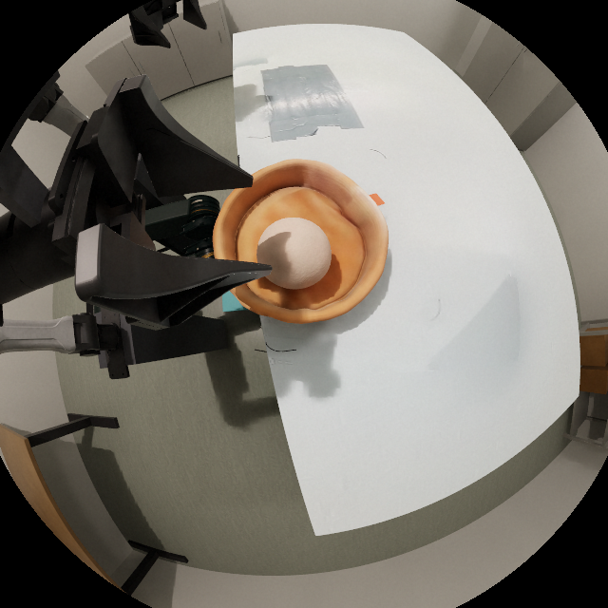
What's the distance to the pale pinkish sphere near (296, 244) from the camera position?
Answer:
Around 23.0 cm.
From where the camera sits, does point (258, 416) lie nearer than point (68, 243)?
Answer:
no
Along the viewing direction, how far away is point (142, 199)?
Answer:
The depth is 13.0 cm.
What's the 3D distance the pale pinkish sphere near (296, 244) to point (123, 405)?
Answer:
That's roughly 153.7 cm.
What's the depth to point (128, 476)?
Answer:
Roughly 97.8 cm.
